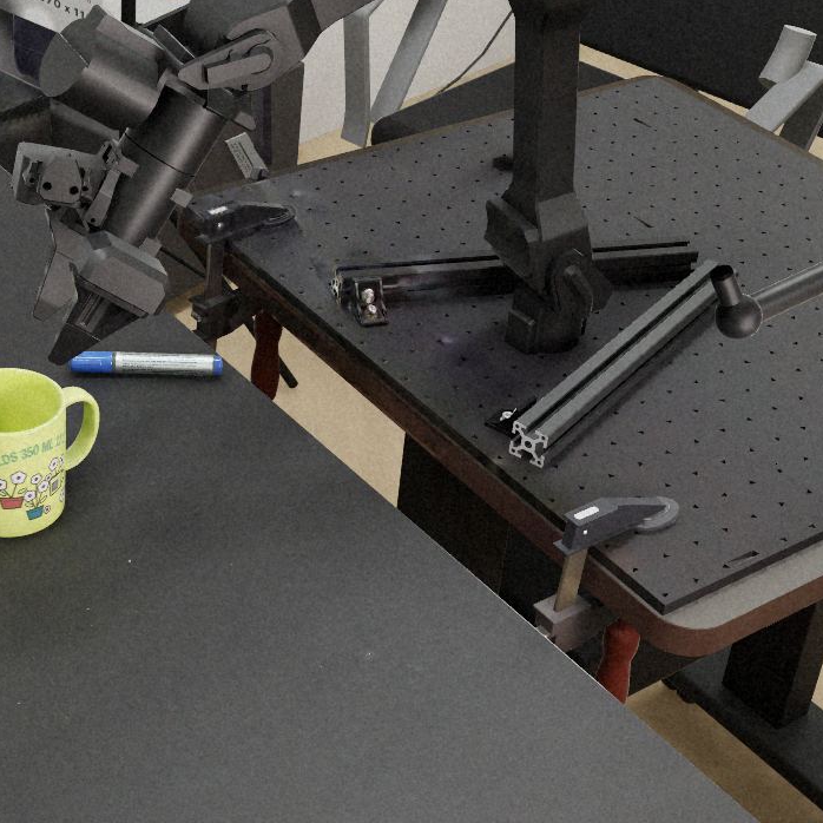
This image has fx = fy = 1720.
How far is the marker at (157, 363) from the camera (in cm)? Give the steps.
Actual size ~ 9.3 cm
Endpoints: (112, 362), (222, 365)
Apparent size = sqrt((222 - 112)**2 + (365 - 362)**2) = 110 px
Distance = focal length * actual size / apparent size = 1720 * 9.3 / 110 = 145.4 cm
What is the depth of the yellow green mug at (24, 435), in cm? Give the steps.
Actual size ~ 12.3 cm
Endpoints: (19, 369), (32, 532)
Apparent size = sqrt((32 - 19)**2 + (532 - 369)**2) = 164 px
Distance = focal length * actual size / apparent size = 1720 * 12.3 / 164 = 129.0 cm
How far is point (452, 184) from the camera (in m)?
1.69
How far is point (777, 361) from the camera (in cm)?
145.6
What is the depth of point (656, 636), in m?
1.21
